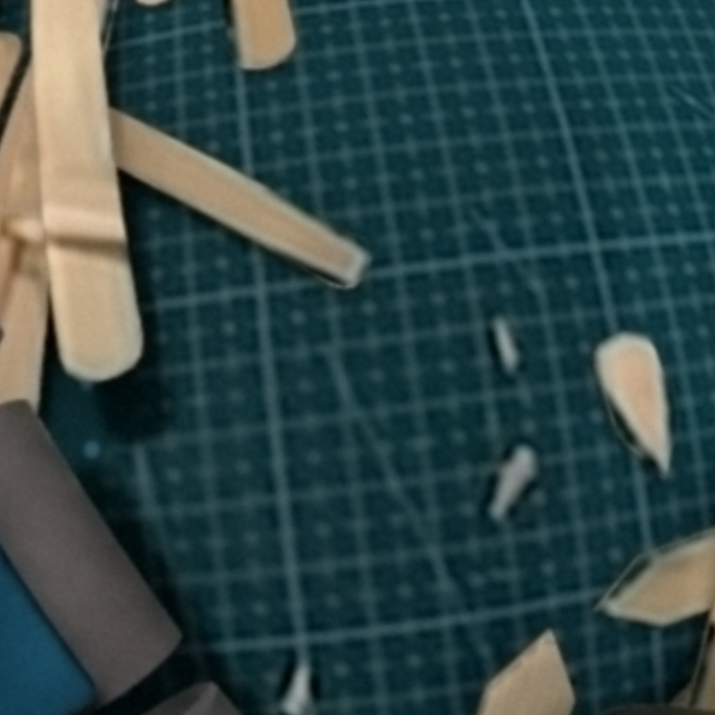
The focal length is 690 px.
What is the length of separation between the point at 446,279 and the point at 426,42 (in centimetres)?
4.3

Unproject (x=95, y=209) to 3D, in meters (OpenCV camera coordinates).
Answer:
(-0.037, -0.021, 0.091)

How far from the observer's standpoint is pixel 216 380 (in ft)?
0.323

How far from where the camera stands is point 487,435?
0.316 ft

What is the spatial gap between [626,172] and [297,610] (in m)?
0.084

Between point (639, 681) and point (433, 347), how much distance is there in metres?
0.059

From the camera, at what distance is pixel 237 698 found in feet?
0.294

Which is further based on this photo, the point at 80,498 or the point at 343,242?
the point at 343,242

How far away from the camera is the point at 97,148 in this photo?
9.4 centimetres

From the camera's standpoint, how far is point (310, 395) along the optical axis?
98mm

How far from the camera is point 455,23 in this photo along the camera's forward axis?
110 mm

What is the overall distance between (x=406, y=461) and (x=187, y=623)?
0.039m

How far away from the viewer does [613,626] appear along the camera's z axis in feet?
0.298

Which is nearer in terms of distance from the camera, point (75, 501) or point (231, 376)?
point (75, 501)

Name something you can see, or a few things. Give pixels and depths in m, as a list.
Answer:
- wood offcut (619, 371): 0.096 m
- pale stick (75, 143): 0.094 m

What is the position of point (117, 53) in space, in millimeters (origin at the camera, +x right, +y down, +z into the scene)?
(-42, -54, 110)

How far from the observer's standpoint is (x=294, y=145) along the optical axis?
0.346 feet
